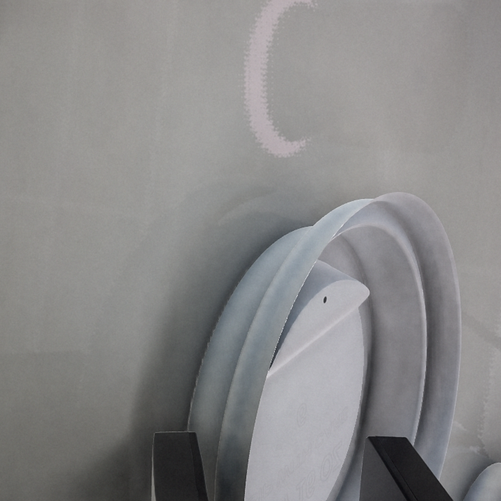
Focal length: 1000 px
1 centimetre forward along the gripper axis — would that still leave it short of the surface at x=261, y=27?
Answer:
yes
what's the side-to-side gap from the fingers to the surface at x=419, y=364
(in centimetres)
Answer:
4.2 to the right
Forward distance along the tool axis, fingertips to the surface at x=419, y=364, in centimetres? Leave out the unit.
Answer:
6.3
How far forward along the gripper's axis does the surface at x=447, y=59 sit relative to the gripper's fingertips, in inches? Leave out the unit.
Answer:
3.8
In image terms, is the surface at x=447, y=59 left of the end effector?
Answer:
no
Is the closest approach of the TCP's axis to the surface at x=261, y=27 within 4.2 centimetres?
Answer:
no
